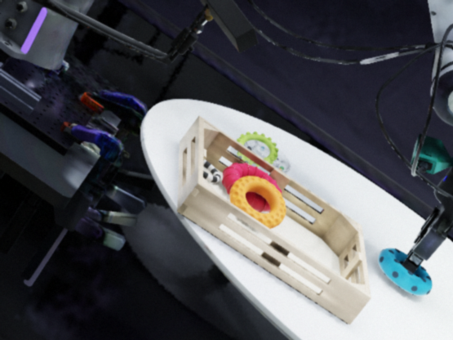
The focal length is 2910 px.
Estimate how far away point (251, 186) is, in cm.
423.5
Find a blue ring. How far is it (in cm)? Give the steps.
Pixel: (421, 278)
Edge pixels: (379, 252), (430, 292)
Span in the image = √((430 − 379)² + (292 − 252)²) = 65 px
Real span ≈ 9.8 cm
Depth = focal length × real span ÷ span in the image = 2910 × 9.8 ÷ 65 = 438.7 cm
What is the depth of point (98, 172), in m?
4.338
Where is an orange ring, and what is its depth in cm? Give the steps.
Pixel: (256, 185)
Edge pixels: (234, 182), (284, 215)
Span in the image = √((284 − 234)² + (215 − 182)²) = 60 px
Real span ≈ 8.7 cm
Depth = focal length × real span ÷ span in the image = 2910 × 8.7 ÷ 60 = 421.9 cm
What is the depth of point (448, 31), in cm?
425.0
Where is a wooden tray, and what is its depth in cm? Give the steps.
Pixel: (289, 252)
Edge pixels: (178, 157), (369, 286)
Span in the image = √((369 − 178)² + (286 − 157)²) = 230 px
Real span ≈ 33.8 cm
Depth = focal length × real span ÷ span in the image = 2910 × 33.8 ÷ 230 = 427.6 cm
